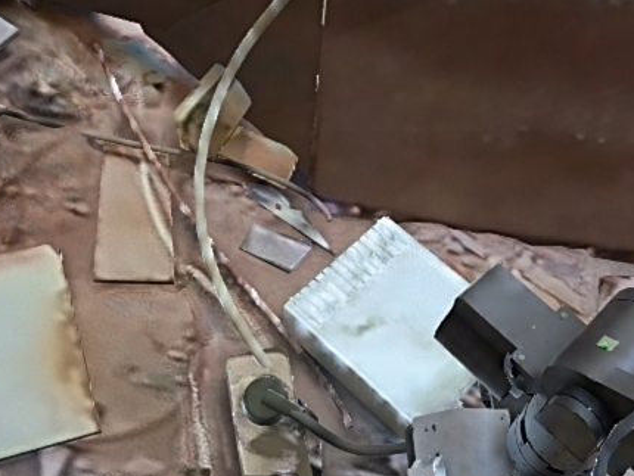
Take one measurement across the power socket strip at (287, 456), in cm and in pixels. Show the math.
Real size ≈ 6.6 cm
Endpoints: (240, 460), (321, 454)
Size in the image = sqrt((321 - 240)^2 + (460 - 454)^2) = 81 px
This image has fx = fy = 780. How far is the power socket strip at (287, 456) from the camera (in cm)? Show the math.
Depth = focal length * real size / size in the image = 780 * 6.6 / 81 = 63.6 cm
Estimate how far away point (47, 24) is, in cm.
82.8
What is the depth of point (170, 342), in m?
0.68
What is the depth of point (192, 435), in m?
0.63
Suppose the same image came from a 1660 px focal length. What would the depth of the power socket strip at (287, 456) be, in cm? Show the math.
Depth = focal length * real size / size in the image = 1660 * 6.6 / 81 = 135.3 cm
